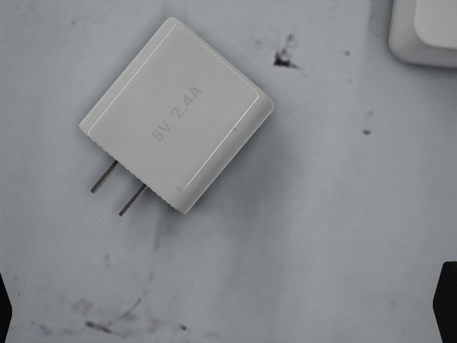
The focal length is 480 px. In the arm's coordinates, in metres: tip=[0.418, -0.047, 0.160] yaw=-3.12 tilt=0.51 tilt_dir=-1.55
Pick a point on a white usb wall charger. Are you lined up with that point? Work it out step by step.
White usb wall charger: pixel (161, 133)
Spot straight below the gripper: (225, 233)
Gap right in the image ≈ -0.020 m
Gap up in the image ≈ 0.038 m
Image right, in the arm's axes = (cos(yaw), sin(yaw)) = (cos(-3.12), sin(-3.12)) = (-1.000, -0.022)
Image up, in the arm's axes = (-sin(yaw), cos(yaw)) = (0.022, -1.000)
Move = gap right × image right + gap up × image up = -0.020 × (-1.000, -0.022) + 0.038 × (0.022, -1.000) = (0.021, -0.038) m
Goal = tip + move = (0.418, -0.047) + (0.021, -0.038) = (0.439, -0.085) m
Length of the move = √(0.021² + (-0.038)²) = 0.043 m
Lined up (within 0.02 m)? 0.043 ≥ 0.02, so no
